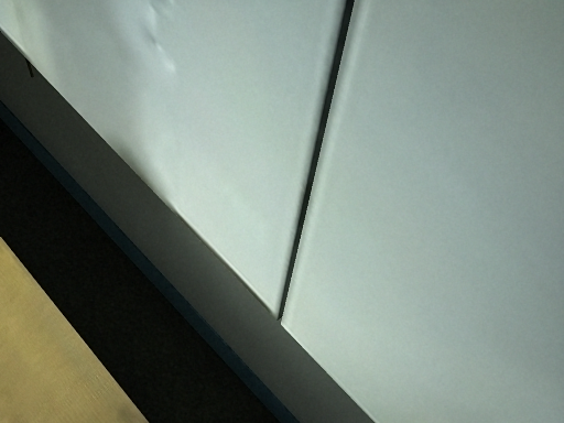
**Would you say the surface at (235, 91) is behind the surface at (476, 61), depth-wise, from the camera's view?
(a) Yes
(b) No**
(a)

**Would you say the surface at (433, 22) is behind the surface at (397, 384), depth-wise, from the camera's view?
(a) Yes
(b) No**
(b)

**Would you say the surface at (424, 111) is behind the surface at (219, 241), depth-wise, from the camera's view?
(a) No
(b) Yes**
(a)

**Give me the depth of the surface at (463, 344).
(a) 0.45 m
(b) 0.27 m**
(a)

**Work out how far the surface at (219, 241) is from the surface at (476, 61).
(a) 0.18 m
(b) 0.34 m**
(b)

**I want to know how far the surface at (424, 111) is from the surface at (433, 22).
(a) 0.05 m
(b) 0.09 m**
(a)

